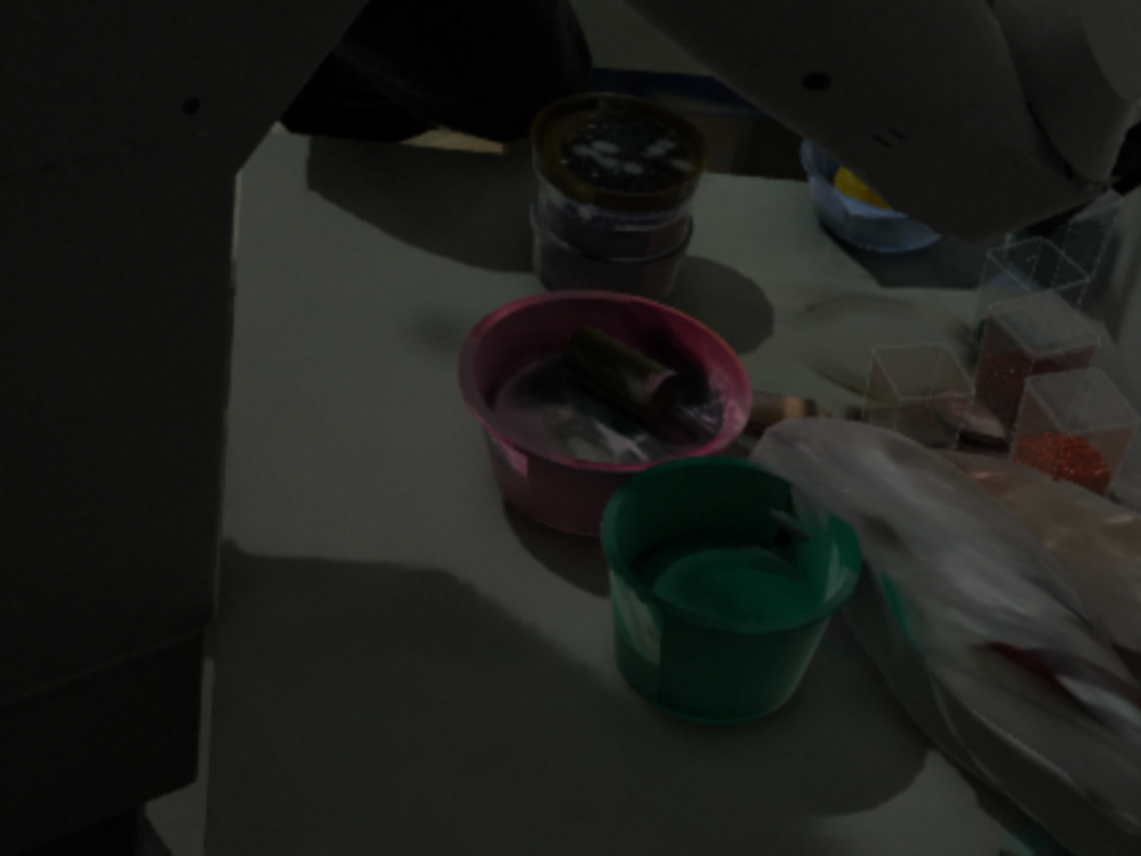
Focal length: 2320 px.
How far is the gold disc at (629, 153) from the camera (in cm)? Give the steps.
Actual size ≈ 10.5 cm
Edges: (530, 137), (705, 166)
Size in pixels = √((705 − 530)² + (166 − 137)²) = 177 px
Depth = focal length × actual size ÷ size in pixels = 2320 × 10.5 ÷ 177 = 137.6 cm
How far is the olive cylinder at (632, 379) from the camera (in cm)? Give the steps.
Actual size ≈ 6.5 cm
Edges: (568, 342), (673, 403)
Size in pixels = √((673 − 568)² + (403 − 342)²) = 121 px
Depth = focal length × actual size ÷ size in pixels = 2320 × 6.5 ÷ 121 = 124.6 cm
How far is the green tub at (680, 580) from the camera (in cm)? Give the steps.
Actual size ≈ 13.6 cm
Edges: (730, 457), (730, 722)
Size in pixels = 722 − 457 = 265 px
Depth = focal length × actual size ÷ size in pixels = 2320 × 13.6 ÷ 265 = 119.1 cm
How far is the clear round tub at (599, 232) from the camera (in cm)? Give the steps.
Actual size ≈ 9.0 cm
Edges: (538, 207), (689, 216)
Size in pixels = √((689 − 538)² + (216 − 207)²) = 151 px
Depth = focal length × actual size ÷ size in pixels = 2320 × 9.0 ÷ 151 = 138.3 cm
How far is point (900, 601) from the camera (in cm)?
114.7
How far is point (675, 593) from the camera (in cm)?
115.2
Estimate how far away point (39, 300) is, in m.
0.959
